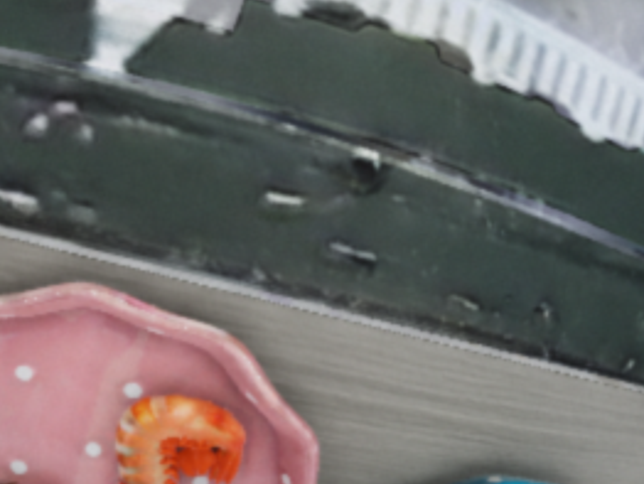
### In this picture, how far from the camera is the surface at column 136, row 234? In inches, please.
8.1 in

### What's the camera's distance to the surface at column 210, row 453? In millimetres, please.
215 mm

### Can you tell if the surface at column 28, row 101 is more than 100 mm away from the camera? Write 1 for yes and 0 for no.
1

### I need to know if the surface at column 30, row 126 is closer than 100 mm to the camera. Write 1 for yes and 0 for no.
0

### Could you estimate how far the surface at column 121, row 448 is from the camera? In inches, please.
7.9 in

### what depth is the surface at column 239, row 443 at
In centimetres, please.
21.4 cm

